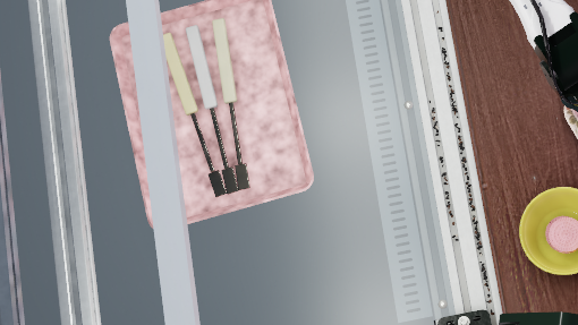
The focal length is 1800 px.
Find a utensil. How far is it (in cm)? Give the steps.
Position in the image: (230, 94)
Edge pixels: (218, 19), (243, 188)
Apparent span = √((243 - 218)² + (188 - 19)²) = 171 px
Real span ≈ 24.3 cm
Distance from the camera = focal length · real span / apparent span = 1800 · 24.3 / 171 = 255.8 cm
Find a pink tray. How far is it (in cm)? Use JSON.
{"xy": [256, 69], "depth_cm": 249.5}
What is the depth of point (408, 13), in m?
2.519
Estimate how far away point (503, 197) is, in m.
2.432
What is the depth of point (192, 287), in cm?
158.2
